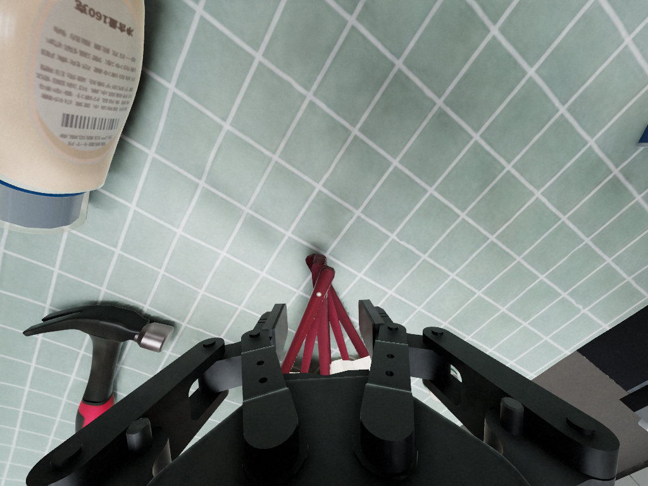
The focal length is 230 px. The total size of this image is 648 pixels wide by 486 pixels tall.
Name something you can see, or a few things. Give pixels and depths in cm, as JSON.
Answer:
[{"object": "folding fan", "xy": [317, 315], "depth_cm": 20.2}]

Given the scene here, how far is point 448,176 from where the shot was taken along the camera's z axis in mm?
179

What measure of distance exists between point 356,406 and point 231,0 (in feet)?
0.685

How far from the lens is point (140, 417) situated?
0.064 meters

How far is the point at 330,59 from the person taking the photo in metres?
0.145

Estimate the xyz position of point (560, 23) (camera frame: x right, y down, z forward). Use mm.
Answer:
(147, -137, 142)

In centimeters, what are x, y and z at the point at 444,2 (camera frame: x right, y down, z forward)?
(7.2, -14.3, 13.6)

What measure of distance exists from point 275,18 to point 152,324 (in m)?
0.264

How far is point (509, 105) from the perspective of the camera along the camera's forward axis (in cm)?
16.0

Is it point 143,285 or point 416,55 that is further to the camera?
point 143,285

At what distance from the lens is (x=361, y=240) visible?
0.198 meters

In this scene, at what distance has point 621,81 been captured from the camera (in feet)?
0.515

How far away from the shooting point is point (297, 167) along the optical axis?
0.172 meters

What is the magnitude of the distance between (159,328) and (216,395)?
165mm

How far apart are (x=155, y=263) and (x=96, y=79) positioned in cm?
13.7

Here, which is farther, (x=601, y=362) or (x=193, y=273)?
(x=601, y=362)

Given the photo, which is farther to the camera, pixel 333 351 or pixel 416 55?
pixel 333 351

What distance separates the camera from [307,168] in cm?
17.2
